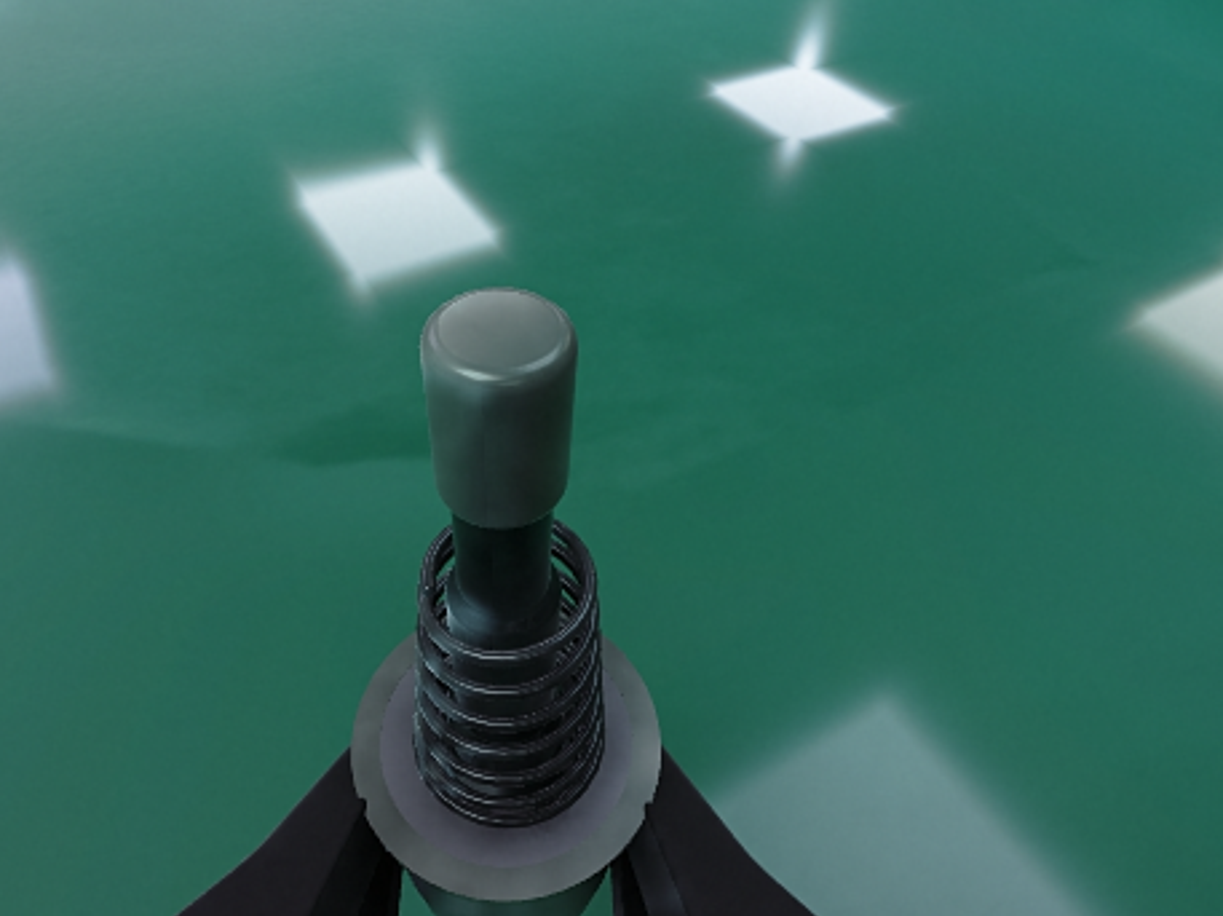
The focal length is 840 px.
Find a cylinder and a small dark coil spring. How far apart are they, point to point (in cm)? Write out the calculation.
Cylinder: at (523, 448), depth ≈ 4.7 cm
Small dark coil spring: at (432, 772), depth ≈ 7.7 cm
Offset across the image ≈ 3.0 cm
Depth offset = 7.7 - 4.7 = 3.0 cm
Distance = sqrt(offset across the image^2 + depth offset^2) = sqrt(3.0^2 + 3.0^2) = 4.2 cm
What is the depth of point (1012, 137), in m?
0.369
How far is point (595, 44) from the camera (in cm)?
42.9
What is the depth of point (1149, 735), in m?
0.186
